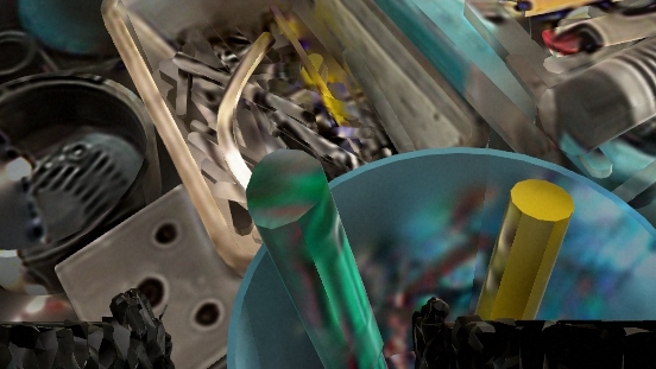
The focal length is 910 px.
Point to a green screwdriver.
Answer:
(360, 368)

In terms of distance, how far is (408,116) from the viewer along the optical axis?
0.393 m

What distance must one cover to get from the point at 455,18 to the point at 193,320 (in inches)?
8.39

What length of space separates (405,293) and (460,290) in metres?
0.017

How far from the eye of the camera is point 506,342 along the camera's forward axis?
0.069 metres

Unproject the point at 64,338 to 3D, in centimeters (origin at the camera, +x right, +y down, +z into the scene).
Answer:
(-1.9, 1.1, 6.4)

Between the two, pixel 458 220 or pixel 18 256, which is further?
pixel 18 256

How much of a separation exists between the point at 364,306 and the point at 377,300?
60mm

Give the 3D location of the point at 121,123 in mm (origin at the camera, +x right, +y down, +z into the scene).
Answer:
(-94, -28, 411)

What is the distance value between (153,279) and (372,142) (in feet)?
0.363

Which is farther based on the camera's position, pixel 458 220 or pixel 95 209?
pixel 95 209

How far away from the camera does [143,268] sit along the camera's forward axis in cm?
33.6

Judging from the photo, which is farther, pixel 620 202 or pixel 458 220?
pixel 458 220

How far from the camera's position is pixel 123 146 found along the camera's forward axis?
407mm

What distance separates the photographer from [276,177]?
0.669 feet

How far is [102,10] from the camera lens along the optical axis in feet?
1.315

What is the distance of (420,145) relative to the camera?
1.289 feet

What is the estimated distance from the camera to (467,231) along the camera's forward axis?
267 millimetres
